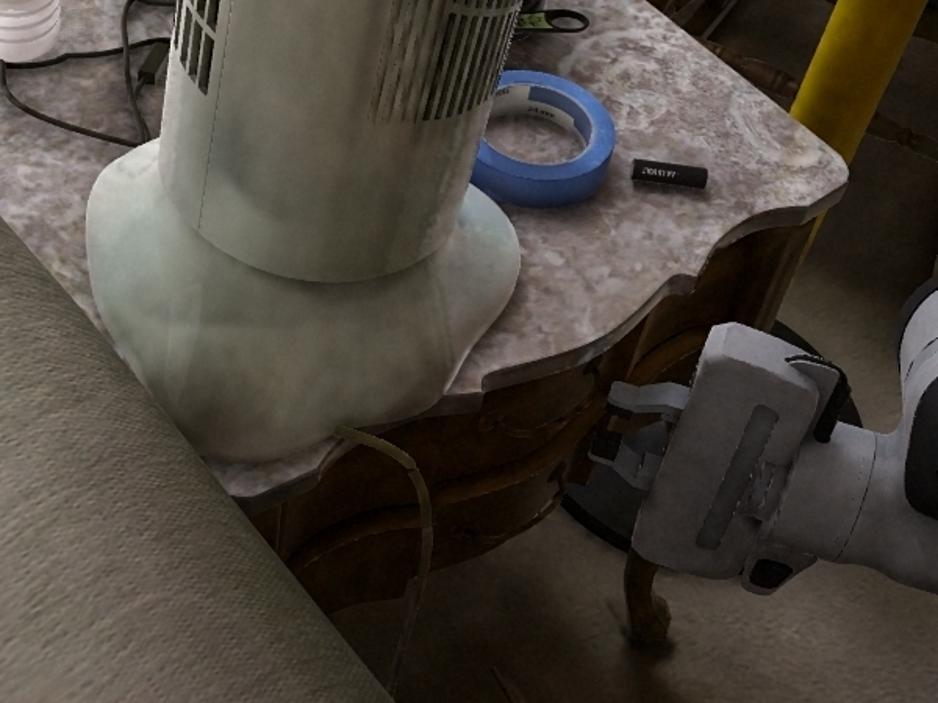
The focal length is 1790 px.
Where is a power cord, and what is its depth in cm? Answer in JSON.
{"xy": [161, 57], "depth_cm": 119.4}
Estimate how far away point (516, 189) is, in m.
1.14
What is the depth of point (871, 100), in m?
1.42
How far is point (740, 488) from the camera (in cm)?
115.5
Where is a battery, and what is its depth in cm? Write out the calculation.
Pixel: (654, 174)
Edge pixels: (630, 168), (707, 179)
Span in pixels = sqrt((707 - 630)^2 + (179 - 168)^2) = 78 px
Physical span ≈ 5.2 cm
Depth = focal length * physical span / span in pixels = 1790 * 5.2 / 78 = 119.3 cm
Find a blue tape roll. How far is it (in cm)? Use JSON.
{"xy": [601, 130], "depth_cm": 117.2}
